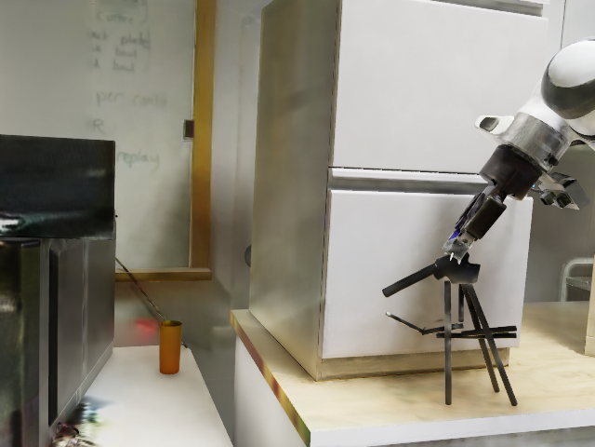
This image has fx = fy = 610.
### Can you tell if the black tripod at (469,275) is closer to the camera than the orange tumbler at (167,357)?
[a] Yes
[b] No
[a] Yes

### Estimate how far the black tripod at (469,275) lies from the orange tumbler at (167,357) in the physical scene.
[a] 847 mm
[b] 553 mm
[a] 847 mm

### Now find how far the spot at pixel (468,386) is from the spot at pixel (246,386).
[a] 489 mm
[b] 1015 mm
[a] 489 mm

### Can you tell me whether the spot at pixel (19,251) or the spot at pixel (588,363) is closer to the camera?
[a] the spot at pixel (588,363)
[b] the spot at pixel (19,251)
[b] the spot at pixel (19,251)

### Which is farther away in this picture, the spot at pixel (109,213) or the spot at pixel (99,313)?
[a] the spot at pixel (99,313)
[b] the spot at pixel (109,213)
[a] the spot at pixel (99,313)

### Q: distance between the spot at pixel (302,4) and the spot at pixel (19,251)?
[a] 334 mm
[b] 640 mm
[b] 640 mm

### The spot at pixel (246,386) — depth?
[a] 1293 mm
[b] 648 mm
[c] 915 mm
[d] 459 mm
[a] 1293 mm

